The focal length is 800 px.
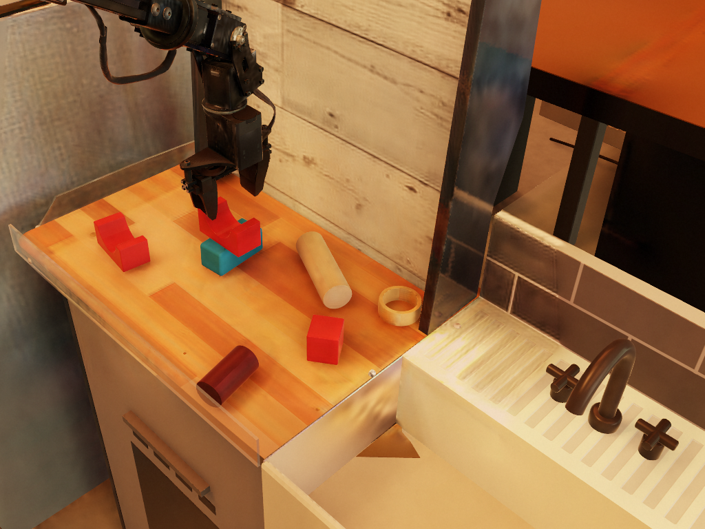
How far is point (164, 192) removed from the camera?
91.0 centimetres

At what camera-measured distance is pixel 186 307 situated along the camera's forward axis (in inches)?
29.98

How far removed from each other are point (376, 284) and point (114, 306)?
252 mm

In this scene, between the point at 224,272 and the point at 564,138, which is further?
the point at 564,138

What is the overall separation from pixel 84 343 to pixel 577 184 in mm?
1107

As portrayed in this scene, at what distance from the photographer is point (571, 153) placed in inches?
81.39

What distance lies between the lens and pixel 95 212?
87.5 cm

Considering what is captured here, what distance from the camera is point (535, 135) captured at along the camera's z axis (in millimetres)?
2136

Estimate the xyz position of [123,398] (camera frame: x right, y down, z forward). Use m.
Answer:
(-0.245, 0.144, 0.861)

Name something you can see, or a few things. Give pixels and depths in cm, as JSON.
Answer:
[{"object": "dark red cylinder", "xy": [230, 382], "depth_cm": 66.1}, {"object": "tan ring", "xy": [398, 317], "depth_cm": 74.4}, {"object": "pale cylinder", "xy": [317, 262], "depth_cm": 77.8}, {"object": "red cube", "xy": [327, 328], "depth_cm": 70.1}, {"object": "red arch block", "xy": [238, 233], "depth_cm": 76.1}]

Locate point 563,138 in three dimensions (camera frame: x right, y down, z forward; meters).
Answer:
(0.559, -0.335, 2.130)

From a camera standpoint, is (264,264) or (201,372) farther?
(264,264)

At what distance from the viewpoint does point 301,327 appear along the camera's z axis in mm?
746

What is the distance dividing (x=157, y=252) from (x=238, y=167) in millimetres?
168

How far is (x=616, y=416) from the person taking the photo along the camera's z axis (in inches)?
25.91

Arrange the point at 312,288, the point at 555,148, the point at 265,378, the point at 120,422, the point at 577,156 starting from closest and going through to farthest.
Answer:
the point at 265,378 → the point at 312,288 → the point at 120,422 → the point at 577,156 → the point at 555,148

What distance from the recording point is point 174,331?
0.736 meters

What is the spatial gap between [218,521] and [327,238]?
311mm
